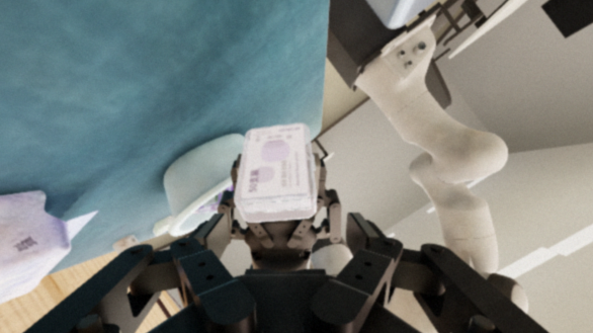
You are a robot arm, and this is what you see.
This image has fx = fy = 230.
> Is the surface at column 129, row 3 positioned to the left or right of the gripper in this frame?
left
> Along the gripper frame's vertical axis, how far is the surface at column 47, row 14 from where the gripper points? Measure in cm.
12.4 cm up
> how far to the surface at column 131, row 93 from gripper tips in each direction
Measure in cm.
14.4 cm left; 9.3 cm up; 8.2 cm forward
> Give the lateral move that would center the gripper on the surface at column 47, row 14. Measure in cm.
13.5 cm left
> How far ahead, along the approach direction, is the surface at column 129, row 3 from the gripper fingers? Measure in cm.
3.3 cm
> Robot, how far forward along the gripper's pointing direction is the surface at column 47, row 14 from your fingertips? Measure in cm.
0.8 cm
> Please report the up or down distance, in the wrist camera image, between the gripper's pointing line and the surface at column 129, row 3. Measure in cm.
14.0 cm up
